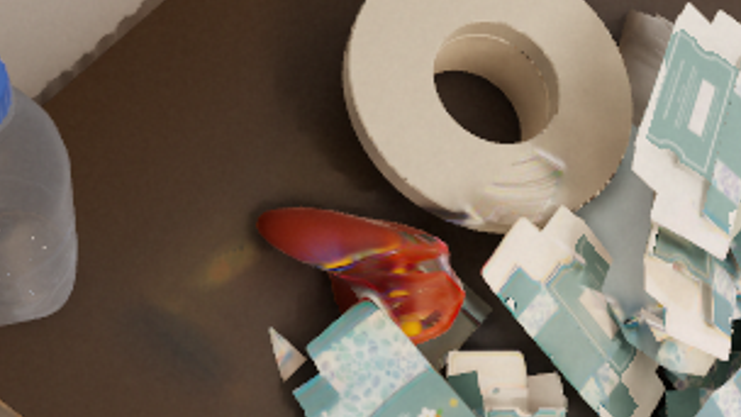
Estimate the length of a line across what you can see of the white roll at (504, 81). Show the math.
Real size ≈ 7.3 cm
Edges: (450, 40), (548, 115)
Apparent size = √((548 - 450)² + (115 - 40)²) = 123 px
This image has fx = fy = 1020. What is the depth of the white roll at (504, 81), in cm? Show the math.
Distance from the camera = focal length · real size / apparent size = 1020 · 7.3 / 123 = 60.5 cm
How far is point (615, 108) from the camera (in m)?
0.605
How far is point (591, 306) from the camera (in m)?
0.575
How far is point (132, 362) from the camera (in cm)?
53.2
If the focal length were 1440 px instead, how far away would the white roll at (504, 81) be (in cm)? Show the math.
Distance from the camera = focal length · real size / apparent size = 1440 · 7.3 / 123 = 85.5 cm
